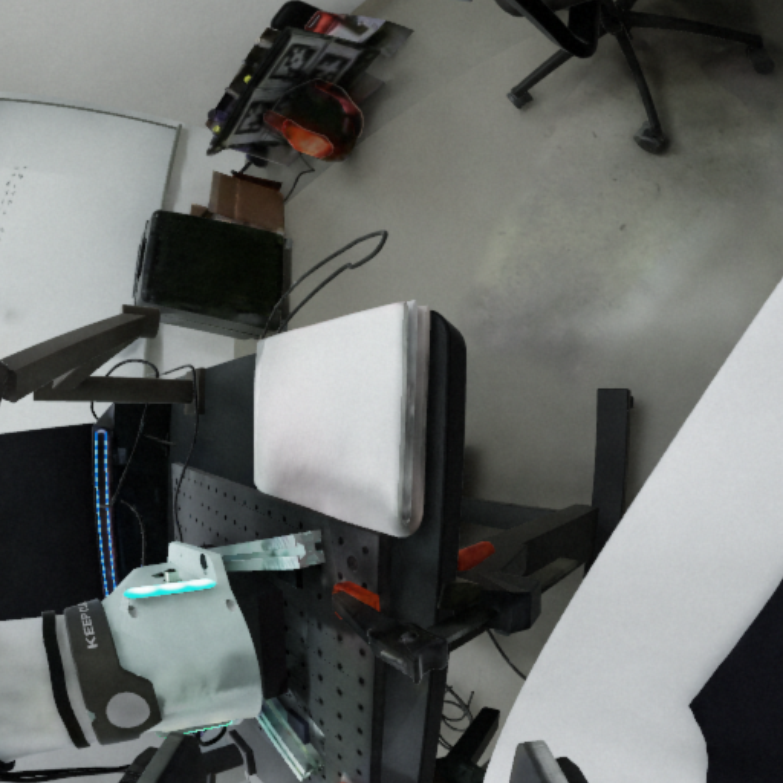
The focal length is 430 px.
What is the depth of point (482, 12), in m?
0.94
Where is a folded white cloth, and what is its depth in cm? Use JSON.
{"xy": [338, 413], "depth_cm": 26.0}
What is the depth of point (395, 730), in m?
0.27
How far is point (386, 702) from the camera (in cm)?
27.6
